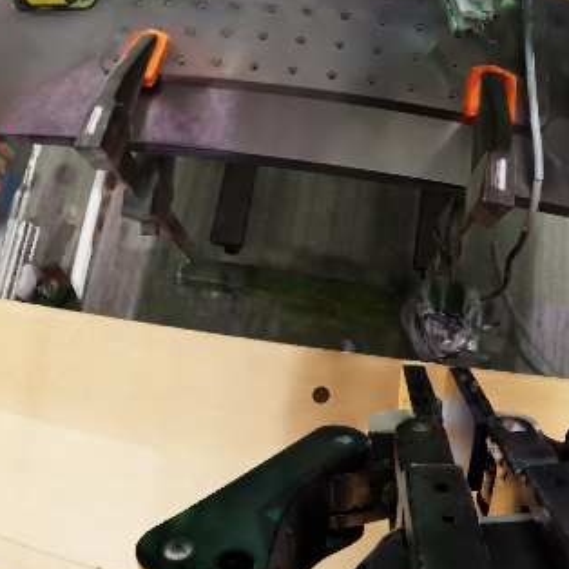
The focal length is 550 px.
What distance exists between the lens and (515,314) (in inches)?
43.28

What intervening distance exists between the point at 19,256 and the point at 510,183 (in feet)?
3.98

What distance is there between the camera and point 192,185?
1262 millimetres

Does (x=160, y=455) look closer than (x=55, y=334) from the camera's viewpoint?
Yes

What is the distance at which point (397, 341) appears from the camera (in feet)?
3.71

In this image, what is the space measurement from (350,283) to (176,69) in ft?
2.51

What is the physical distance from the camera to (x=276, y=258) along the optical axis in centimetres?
119.9

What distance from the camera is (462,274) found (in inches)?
45.19

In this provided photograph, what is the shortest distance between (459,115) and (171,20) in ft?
0.68

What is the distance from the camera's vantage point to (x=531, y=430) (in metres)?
0.12

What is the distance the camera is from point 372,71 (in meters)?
0.32

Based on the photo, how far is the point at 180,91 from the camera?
0.35m

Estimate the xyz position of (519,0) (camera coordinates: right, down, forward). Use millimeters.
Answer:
(162, -205, 329)

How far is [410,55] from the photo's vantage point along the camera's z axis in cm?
32.5

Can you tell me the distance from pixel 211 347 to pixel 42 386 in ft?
0.35

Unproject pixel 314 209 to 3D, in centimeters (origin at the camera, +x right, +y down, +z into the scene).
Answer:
(6.6, -16.8, 121.7)

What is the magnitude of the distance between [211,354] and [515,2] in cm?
31.4

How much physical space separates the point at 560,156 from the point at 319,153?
15.4cm

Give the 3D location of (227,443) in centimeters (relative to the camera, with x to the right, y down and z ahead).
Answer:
(-3.1, 8.2, 27.8)
